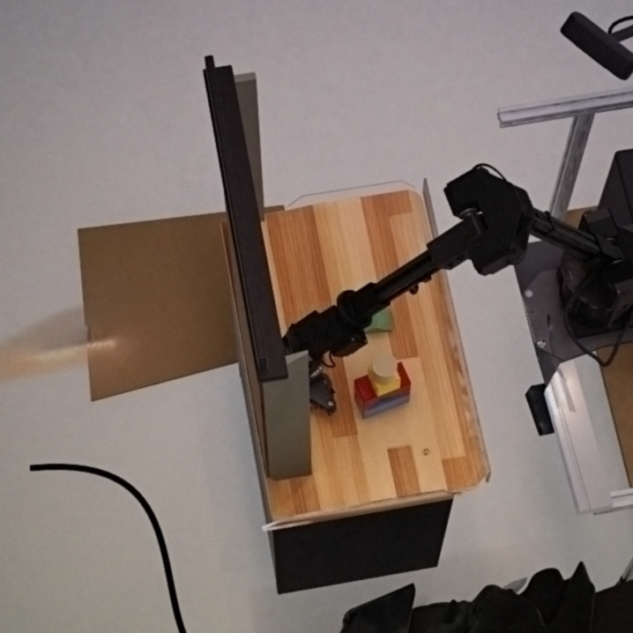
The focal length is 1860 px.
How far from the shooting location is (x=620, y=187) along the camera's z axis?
2.399m

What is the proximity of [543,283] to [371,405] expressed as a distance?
263 millimetres

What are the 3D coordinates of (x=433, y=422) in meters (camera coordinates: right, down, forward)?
(0.138, 0.125, 2.187)

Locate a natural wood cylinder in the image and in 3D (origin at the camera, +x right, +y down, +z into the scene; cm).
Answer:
[380, 369], at (7.2, 6.0, 208.7)

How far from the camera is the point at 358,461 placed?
7.117ft

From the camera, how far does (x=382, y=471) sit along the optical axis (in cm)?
216.5

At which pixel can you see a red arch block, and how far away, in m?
(365,385), 2.143 m

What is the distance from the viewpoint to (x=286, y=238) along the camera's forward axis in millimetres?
2278

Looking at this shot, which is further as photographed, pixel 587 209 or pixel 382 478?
pixel 587 209

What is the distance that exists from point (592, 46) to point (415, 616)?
2.189 feet

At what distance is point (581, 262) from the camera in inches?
83.83

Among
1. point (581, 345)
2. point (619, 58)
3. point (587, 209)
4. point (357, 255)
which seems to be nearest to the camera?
point (619, 58)

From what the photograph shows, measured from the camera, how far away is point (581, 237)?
2.009 metres

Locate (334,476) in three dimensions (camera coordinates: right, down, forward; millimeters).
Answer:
(21, 186, 2163)

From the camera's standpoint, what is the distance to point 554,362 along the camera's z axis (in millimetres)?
2197

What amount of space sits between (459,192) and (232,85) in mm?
266

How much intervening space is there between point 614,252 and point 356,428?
368mm

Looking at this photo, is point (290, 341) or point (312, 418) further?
point (312, 418)

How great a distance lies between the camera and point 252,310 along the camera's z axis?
181.1cm
